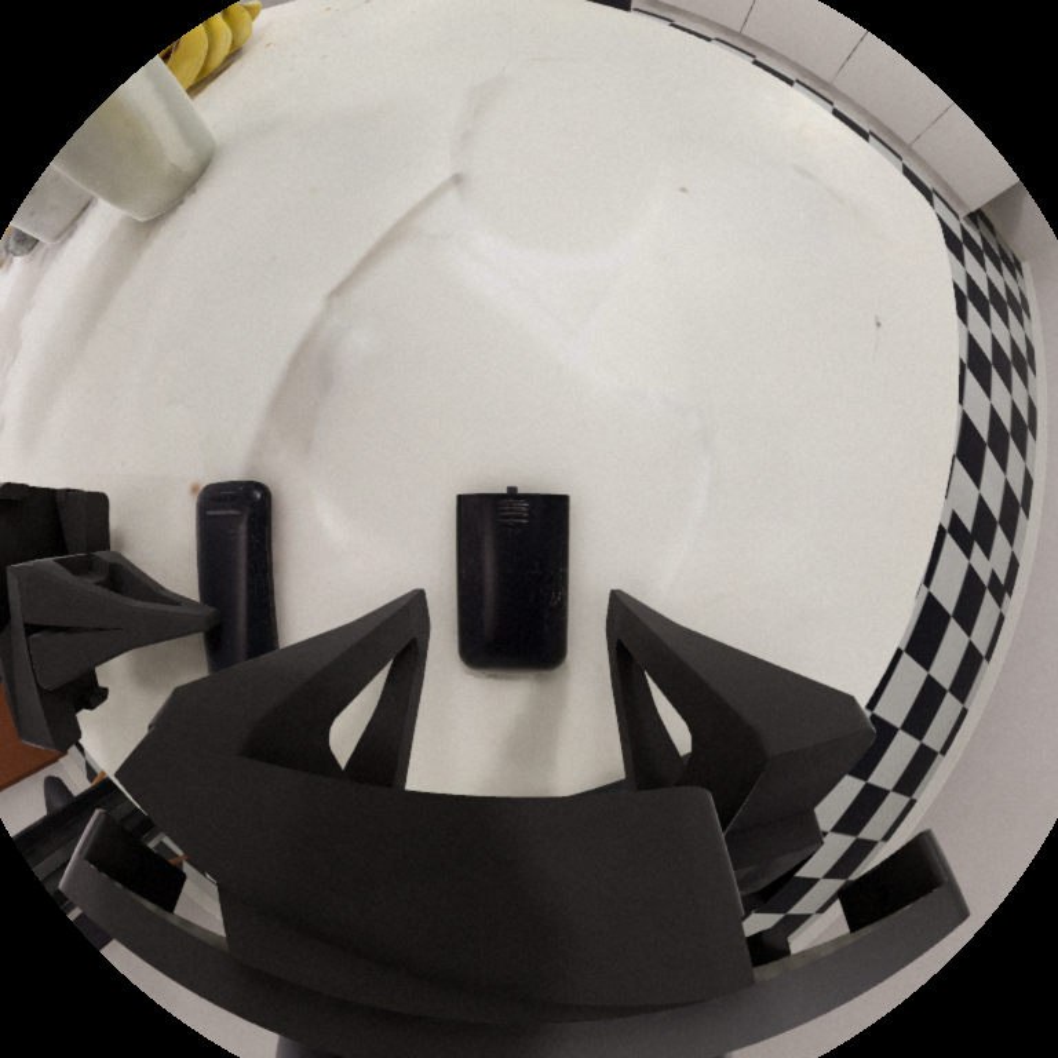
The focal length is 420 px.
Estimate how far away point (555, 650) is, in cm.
13.1
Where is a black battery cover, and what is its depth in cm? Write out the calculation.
Location: (495, 568)
Edge pixels: (513, 486), (513, 675)
Size in pixels = 675 − 486 = 189 px
Real size ≈ 6.1 cm
Depth = focal length × real size / size in pixels = 420 × 6.1 / 189 = 13.6 cm
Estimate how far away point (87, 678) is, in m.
0.108
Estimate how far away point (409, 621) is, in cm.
9.6
